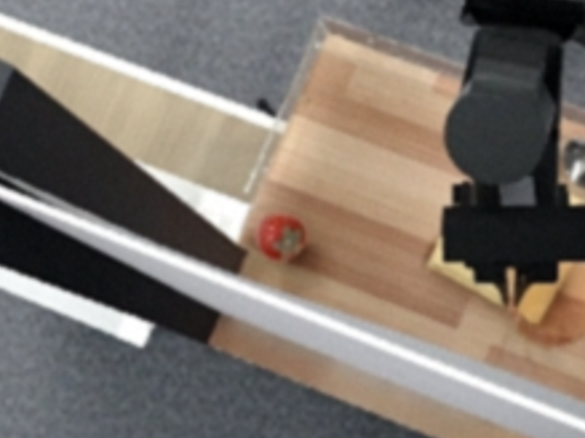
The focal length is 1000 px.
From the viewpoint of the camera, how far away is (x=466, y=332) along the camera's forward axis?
2.667ft

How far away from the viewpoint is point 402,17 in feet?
5.042

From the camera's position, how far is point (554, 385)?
787 millimetres

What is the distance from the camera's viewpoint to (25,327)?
154.6cm

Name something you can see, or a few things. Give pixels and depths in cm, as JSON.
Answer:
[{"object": "red strawberry", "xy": [276, 228], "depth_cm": 82.5}, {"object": "spoon", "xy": [583, 158], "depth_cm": 82.4}]

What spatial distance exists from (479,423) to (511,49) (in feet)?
1.168

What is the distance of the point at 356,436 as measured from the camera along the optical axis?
1.403m

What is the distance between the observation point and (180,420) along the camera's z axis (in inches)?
57.60

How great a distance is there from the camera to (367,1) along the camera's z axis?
155.4 centimetres

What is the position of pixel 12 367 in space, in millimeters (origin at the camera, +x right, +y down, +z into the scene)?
(-410, 222, 1536)

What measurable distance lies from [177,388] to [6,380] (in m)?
0.259

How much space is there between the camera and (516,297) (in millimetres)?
715

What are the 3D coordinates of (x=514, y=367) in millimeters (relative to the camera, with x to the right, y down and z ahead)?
(181, 121, 798)

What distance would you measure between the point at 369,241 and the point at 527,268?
0.241 metres
